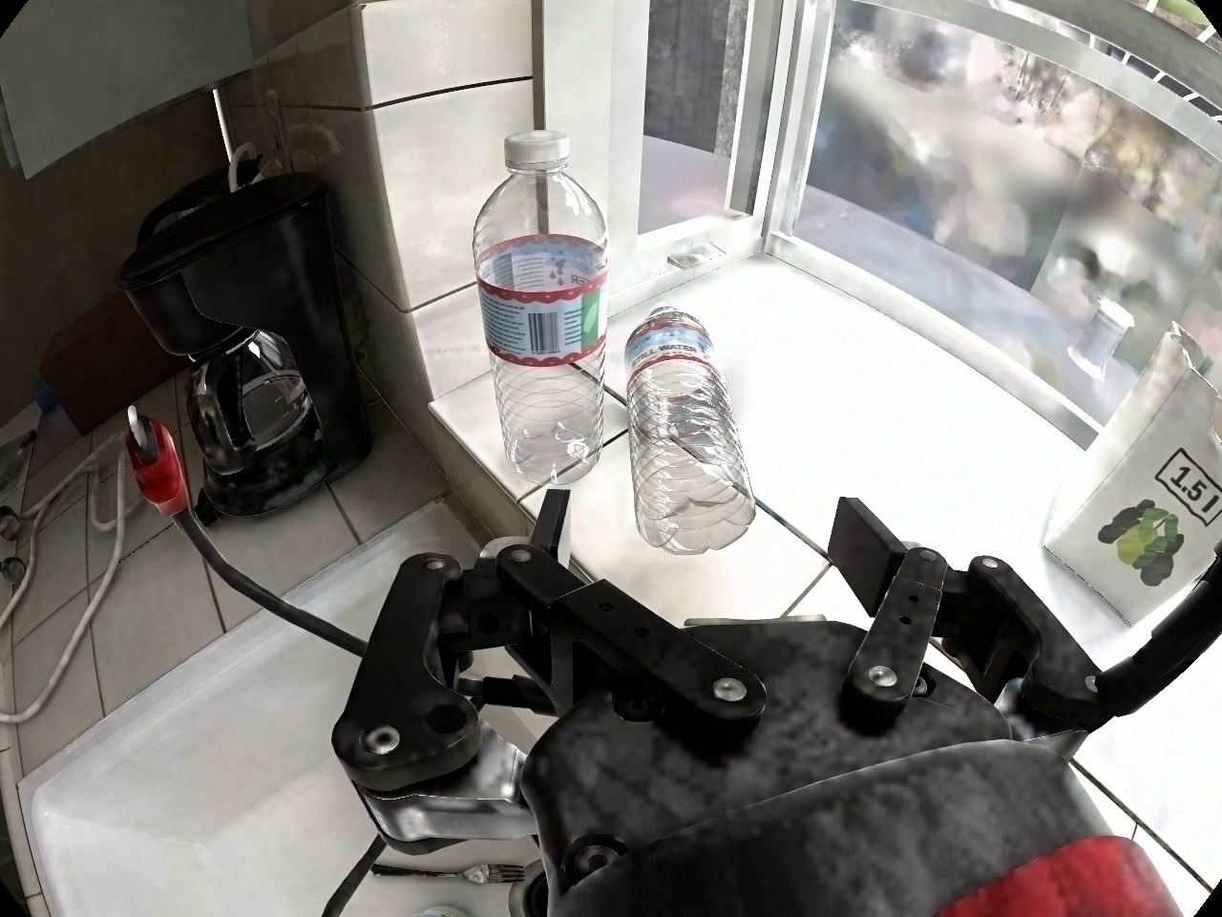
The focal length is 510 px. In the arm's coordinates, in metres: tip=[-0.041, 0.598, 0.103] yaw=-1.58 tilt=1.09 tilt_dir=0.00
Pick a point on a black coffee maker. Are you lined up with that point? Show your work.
Black coffee maker: at (258, 227)
Where the gripper would land if lowered straight down: (662, 634)
Offset right in the picture ≈ -0.264 m
Offset up in the picture ≈ 0.176 m
Picture right, in the arm's axes = (cos(yaw), sin(yaw)) = (cos(-1.58), sin(-1.58)) = (-0.009, -1.000)
Picture up, in the arm's axes = (-sin(yaw), cos(yaw)) = (1.000, -0.009)
Move = offset right × picture right + offset up × picture up = -0.264 × (-0.009, -1.000) + 0.176 × (1.000, -0.009) = (0.178, 0.262) m
Goal = tip + move = (-0.041, 0.598) + (0.178, 0.262) = (0.137, 0.860) m
Length of the move = √(0.178² + 0.262²) = 0.317 m
Lined up (within 0.02 m)? 0.317 ≥ 0.02, so no
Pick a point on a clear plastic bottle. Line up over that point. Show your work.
Clear plastic bottle: at (687, 459)
Where the gripper would land if lowered straight down: (662, 634)
Offset right in the picture ≈ 0.008 m
Offset up in the picture ≈ 0.062 m
Picture right, in the arm's axes = (cos(yaw), sin(yaw)) = (cos(-1.58), sin(-1.58)) = (-0.009, -1.000)
Picture up, in the arm's axes = (-sin(yaw), cos(yaw)) = (1.000, -0.009)
Move = offset right × picture right + offset up × picture up = 0.008 × (-0.009, -1.000) + 0.062 × (1.000, -0.009) = (0.062, -0.009) m
Goal = tip + move = (-0.041, 0.598) + (0.062, -0.009) = (0.021, 0.589) m
Length of the move = √(0.062² + (-0.009)²) = 0.063 m
Lined up before moving (within 0.02 m)? 0.063 ≥ 0.02, so no
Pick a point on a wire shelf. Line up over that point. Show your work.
Wire shelf: at (964, 10)
Where the gripper would land if lowered straight down: (662, 634)
Offset right in the picture ≈ 0.214 m
Offset up in the picture ≈ 0.277 m
Picture right, in the arm's axes = (cos(yaw), sin(yaw)) = (cos(-1.58), sin(-1.58)) = (-0.009, -1.000)
Picture up, in the arm's axes = (-sin(yaw), cos(yaw)) = (1.000, -0.009)
Move = offset right × picture right + offset up × picture up = 0.214 × (-0.009, -1.000) + 0.277 × (1.000, -0.009) = (0.275, -0.216) m
Goal = tip + move = (-0.041, 0.598) + (0.275, -0.216) = (0.234, 0.382) m
Length of the move = √(0.275² + (-0.216)²) = 0.350 m
Lined up before moving (within 0.02 m)? 0.350 ≥ 0.02, so no
